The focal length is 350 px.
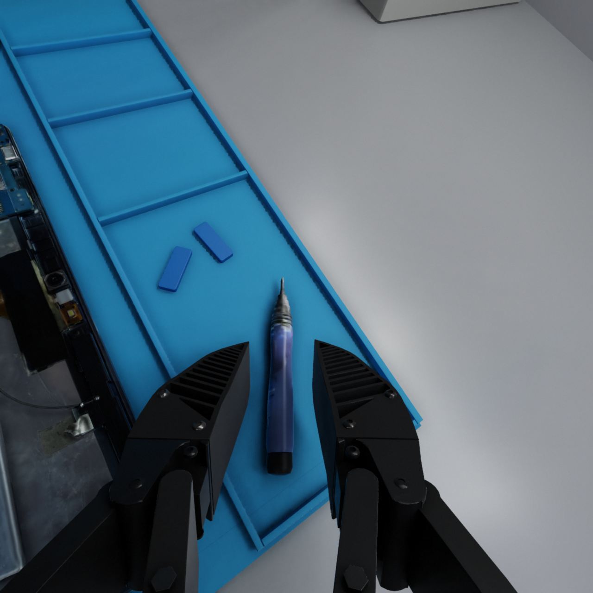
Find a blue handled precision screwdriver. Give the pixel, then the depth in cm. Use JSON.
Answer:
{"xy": [284, 398], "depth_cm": 16.0}

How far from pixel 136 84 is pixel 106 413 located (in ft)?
0.693

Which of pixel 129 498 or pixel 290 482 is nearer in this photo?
pixel 129 498

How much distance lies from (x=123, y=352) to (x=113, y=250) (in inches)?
2.20

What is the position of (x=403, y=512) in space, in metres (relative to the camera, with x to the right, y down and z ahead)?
(0.023, 0.046, 0.076)

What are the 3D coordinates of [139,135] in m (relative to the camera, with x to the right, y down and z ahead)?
(-0.097, -0.099, 0.219)

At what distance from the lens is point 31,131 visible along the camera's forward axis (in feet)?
0.669

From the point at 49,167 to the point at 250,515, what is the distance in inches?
8.15

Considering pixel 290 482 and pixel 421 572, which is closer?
pixel 421 572

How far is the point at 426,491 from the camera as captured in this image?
8.1 centimetres

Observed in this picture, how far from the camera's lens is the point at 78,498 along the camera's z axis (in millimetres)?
134

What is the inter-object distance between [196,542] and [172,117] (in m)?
0.234

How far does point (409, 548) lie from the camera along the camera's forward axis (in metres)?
0.080

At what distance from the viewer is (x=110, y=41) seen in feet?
0.804

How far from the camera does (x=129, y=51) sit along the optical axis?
0.809 feet

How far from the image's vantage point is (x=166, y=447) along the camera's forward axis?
3.60 inches

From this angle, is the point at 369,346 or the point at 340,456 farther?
the point at 369,346

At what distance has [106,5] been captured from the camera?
261 mm
